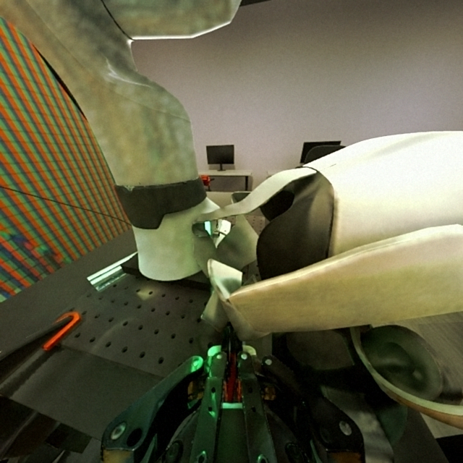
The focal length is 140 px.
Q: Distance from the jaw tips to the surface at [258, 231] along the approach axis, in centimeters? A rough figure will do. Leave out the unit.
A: 25
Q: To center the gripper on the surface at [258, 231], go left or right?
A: right
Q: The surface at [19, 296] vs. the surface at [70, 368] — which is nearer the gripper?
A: surface at [70, 368]
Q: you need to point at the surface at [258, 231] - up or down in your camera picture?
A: up
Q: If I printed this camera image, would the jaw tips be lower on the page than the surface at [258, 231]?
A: yes
